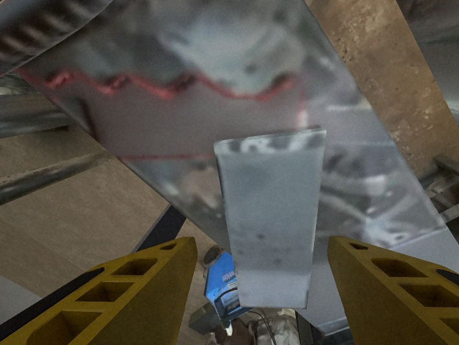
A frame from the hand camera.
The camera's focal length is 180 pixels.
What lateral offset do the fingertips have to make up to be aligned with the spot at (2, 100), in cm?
left: 12.5
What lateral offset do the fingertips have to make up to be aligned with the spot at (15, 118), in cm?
left: 12.8
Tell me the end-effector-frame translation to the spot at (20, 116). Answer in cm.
left: 12.8, up: 5.9, forward: 2.3
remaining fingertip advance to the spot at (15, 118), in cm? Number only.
2.0
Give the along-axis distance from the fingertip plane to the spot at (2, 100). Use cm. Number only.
1.7
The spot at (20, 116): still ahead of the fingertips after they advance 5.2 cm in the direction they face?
no
